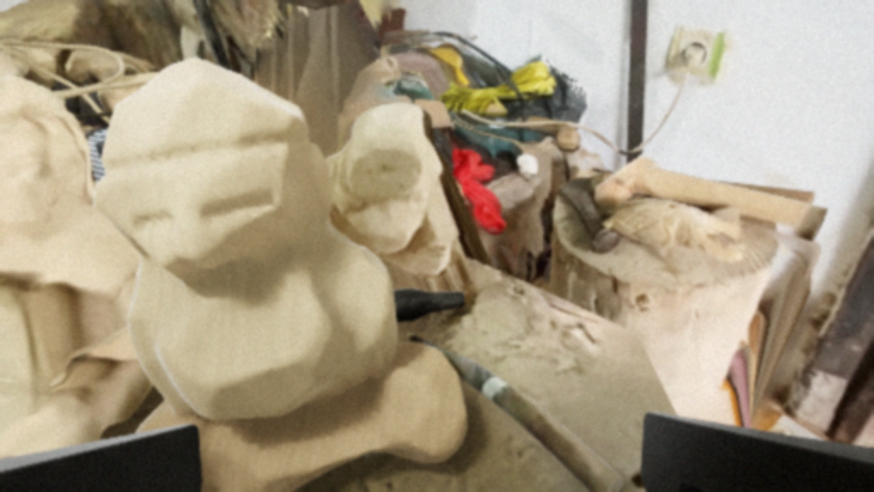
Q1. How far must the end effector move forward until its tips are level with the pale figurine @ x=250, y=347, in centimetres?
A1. 6.9 centimetres

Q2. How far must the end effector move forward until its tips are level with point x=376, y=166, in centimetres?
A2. 26.4 centimetres

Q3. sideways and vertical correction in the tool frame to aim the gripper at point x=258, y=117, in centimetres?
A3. 5.2 centimetres left; 7.3 centimetres up

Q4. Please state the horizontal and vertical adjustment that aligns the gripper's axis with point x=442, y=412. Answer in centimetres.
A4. 0.6 centimetres right; 4.5 centimetres down

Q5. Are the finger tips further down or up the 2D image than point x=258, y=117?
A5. down

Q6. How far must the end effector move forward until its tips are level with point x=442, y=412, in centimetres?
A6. 10.5 centimetres

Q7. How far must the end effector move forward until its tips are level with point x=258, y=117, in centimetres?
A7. 6.3 centimetres

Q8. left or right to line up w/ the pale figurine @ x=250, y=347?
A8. left

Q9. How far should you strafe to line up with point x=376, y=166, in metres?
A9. 0.041 metres left

